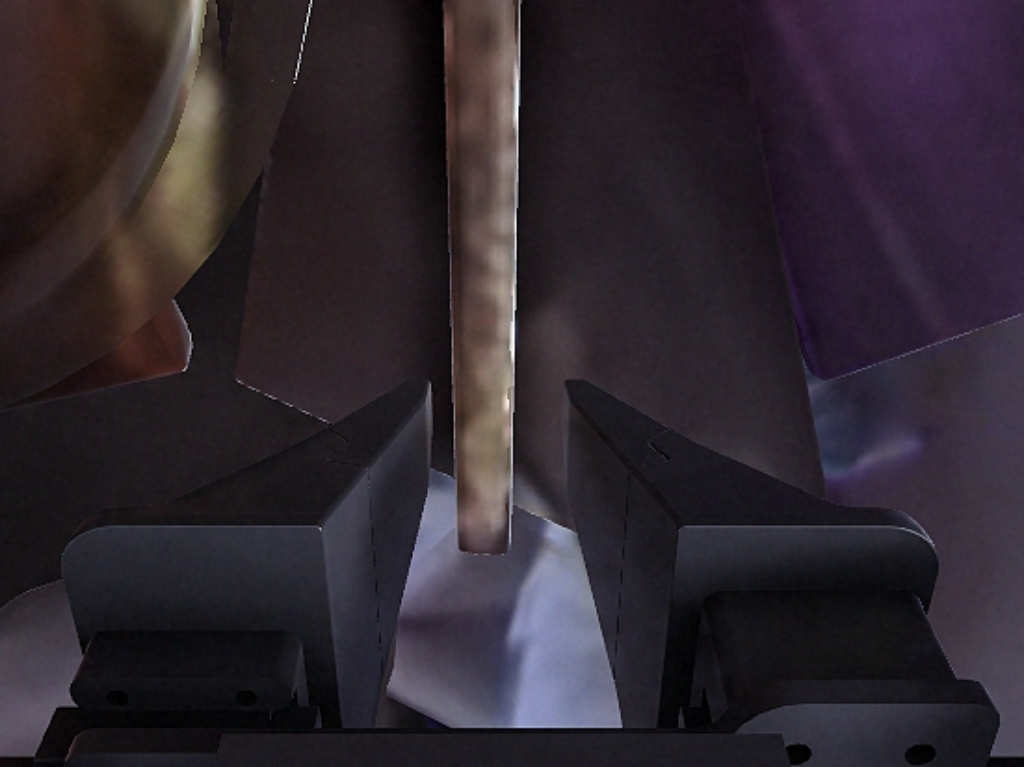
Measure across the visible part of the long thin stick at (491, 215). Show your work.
Physical size ≈ 1.4 cm
Opposite edges: (448, 215), (516, 215)
Size in the image = 516 - 448 = 68 px
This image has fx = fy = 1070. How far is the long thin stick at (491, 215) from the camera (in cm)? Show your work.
Distance = focal length · physical size / size in the image = 1070 · 1.4 / 68 = 22.0 cm
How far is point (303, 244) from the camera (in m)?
0.24
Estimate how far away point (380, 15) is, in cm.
20.4
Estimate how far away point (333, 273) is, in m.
0.24
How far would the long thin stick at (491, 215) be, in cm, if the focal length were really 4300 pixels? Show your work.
Distance = focal length · physical size / size in the image = 4300 · 1.4 / 68 = 88.5 cm
